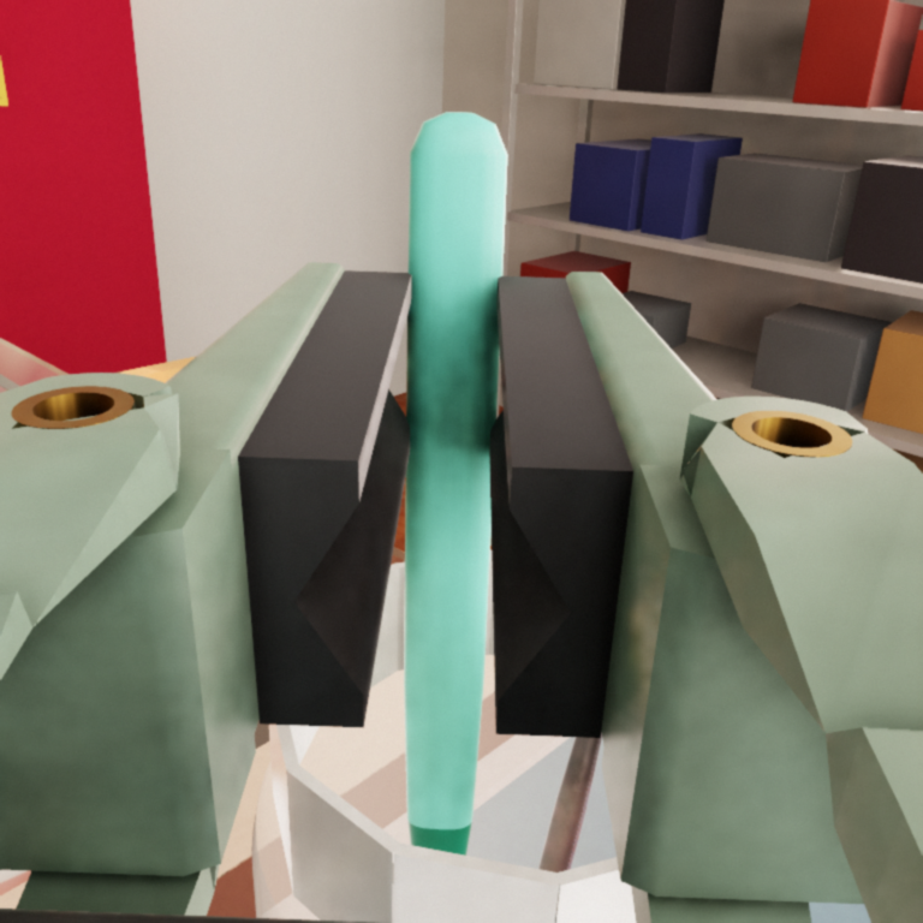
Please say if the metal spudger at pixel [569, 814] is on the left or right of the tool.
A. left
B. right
B

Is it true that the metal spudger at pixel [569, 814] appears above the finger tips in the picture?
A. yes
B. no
B

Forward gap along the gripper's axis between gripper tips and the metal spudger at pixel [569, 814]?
0.6 centimeters.

